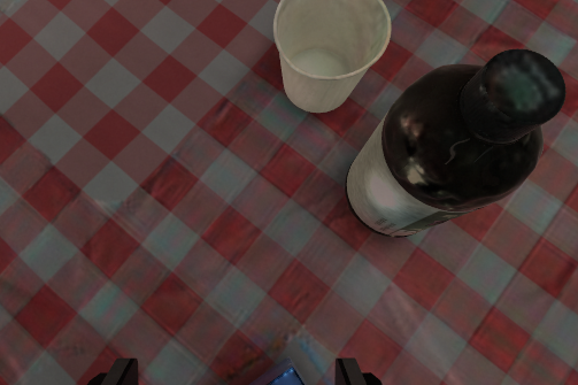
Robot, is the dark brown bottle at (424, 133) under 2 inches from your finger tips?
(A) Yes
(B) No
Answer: B
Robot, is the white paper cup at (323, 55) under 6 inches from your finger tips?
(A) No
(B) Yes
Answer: A
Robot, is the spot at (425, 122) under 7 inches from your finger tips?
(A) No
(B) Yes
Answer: B
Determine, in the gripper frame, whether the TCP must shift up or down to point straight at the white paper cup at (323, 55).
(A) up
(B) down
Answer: A
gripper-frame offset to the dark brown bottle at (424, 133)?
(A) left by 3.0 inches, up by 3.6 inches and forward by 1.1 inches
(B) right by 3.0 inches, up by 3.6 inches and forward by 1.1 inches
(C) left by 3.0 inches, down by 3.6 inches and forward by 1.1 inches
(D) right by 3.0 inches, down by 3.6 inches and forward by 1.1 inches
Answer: B
